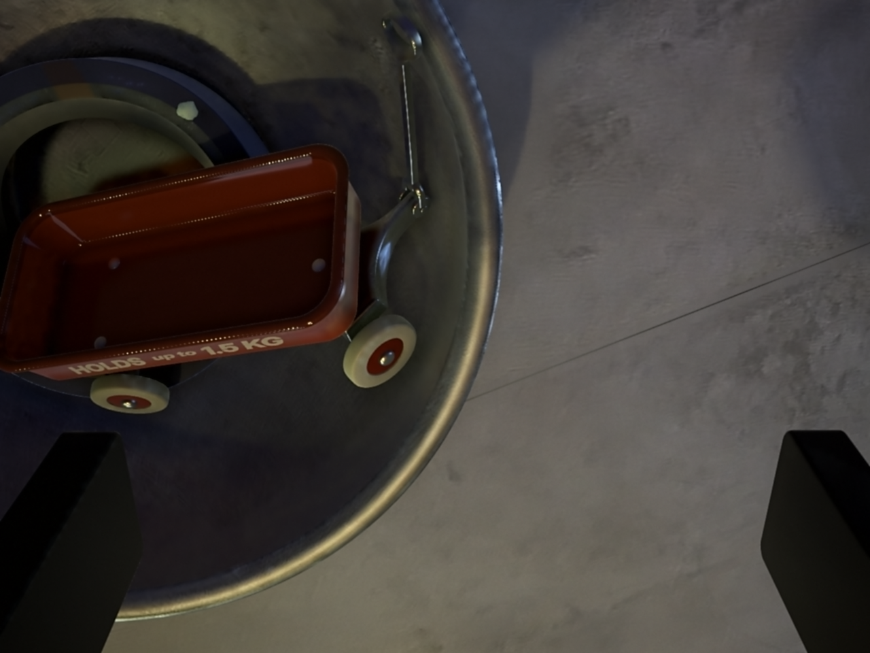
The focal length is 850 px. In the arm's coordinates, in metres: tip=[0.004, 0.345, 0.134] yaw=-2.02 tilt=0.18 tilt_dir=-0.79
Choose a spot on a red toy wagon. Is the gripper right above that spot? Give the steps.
Red toy wagon: at (213, 247)
Going straight down, the gripper lands at: (416, 252)
Error right in the picture ≈ -0.055 m
Error up in the picture ≈ 0.003 m
Picture right, in the arm's axes = (cos(yaw), sin(yaw)) = (cos(-2.02), sin(-2.02)) = (-0.434, -0.901)
Picture up, in the arm's axes = (-sin(yaw), cos(yaw)) = (0.901, -0.434)
Move = error right * picture right + error up * picture up = -0.055 * (-0.434, -0.901) + 0.003 * (0.901, -0.434) = (0.027, 0.048) m
Goal = tip + move = (0.004, 0.345) + (0.027, 0.048) = (0.031, 0.393) m
Distance to move = sqrt(0.027^2 + 0.048^2) = 0.055 m
Lined up (within 0.02 m)? 0.055 >= 0.02, so no
